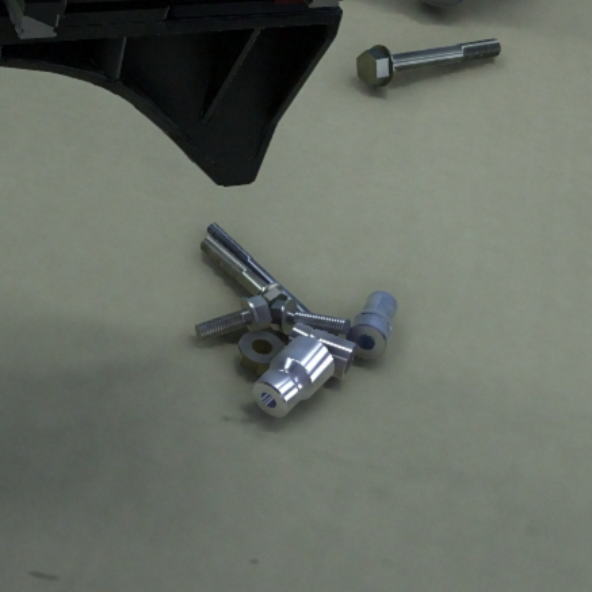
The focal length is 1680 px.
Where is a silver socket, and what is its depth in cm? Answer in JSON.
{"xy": [290, 373], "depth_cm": 52.2}
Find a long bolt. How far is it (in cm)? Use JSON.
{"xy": [374, 71], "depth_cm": 66.9}
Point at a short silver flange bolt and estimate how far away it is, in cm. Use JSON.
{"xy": [251, 310], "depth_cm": 54.5}
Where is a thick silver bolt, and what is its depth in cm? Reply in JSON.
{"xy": [235, 264], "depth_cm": 56.8}
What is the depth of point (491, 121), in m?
0.678
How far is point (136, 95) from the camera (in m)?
0.451
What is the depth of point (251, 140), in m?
0.495
